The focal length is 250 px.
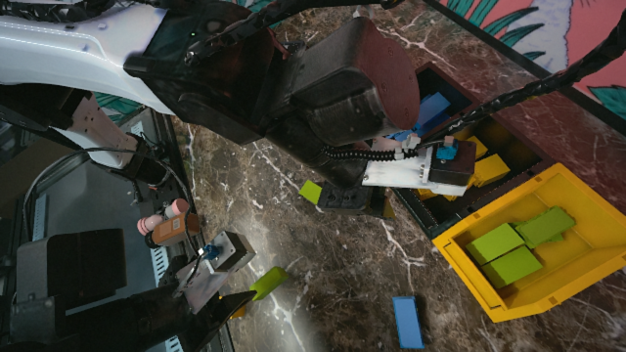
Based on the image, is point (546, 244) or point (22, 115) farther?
point (546, 244)

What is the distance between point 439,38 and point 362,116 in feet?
1.715

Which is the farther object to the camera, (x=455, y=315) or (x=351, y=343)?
(x=351, y=343)

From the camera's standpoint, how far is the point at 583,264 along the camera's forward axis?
11.87 inches

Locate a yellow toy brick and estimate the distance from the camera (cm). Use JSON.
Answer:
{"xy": [486, 168], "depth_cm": 38.2}

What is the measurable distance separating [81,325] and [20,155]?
3.763 ft

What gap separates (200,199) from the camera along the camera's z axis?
1.887 feet

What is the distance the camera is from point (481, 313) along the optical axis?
349mm

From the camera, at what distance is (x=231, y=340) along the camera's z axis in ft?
1.444

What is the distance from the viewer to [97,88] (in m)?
0.199

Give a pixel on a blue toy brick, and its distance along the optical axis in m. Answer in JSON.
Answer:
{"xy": [408, 310], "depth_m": 0.356}

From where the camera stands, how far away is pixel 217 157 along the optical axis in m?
0.606

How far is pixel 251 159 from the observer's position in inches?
22.52

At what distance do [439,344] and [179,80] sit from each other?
43.8 centimetres

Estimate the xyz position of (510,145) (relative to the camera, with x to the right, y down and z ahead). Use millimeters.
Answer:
(286, -45, 363)

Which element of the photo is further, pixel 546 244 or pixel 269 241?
pixel 269 241

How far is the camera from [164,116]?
0.733m

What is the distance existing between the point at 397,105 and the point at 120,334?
303mm

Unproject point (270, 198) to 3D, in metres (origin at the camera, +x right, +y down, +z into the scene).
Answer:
(-0.088, 0.046, 0.520)

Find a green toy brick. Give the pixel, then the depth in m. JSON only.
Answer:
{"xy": [498, 267], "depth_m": 0.347}
